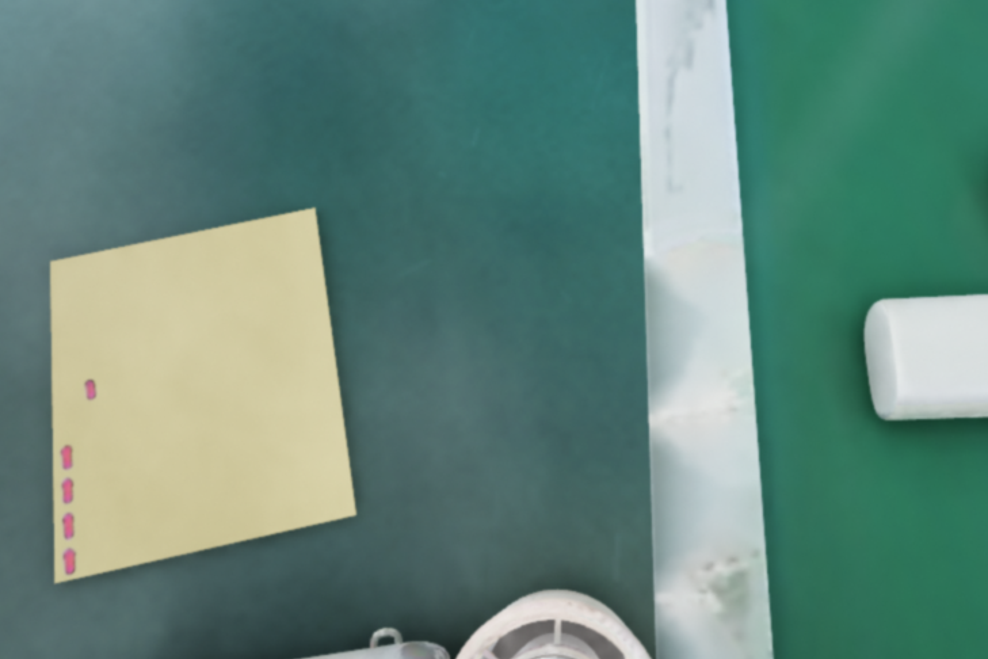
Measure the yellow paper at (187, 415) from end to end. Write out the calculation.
Real size ≈ 12.1 cm
Edges: (163, 238), (205, 549)
Size in the image = √((205 - 163)² + (549 - 238)²) = 314 px
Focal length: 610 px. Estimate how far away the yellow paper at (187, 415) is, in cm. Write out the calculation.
Distance from the camera = focal length × real size / size in the image = 610 × 12.1 / 314 = 23.5 cm
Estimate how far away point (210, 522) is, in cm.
20.8
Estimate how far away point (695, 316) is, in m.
0.23
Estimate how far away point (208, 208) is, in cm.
24.0
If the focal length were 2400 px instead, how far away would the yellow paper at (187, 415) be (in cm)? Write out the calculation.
Distance from the camera = focal length × real size / size in the image = 2400 × 12.1 / 314 = 92.5 cm
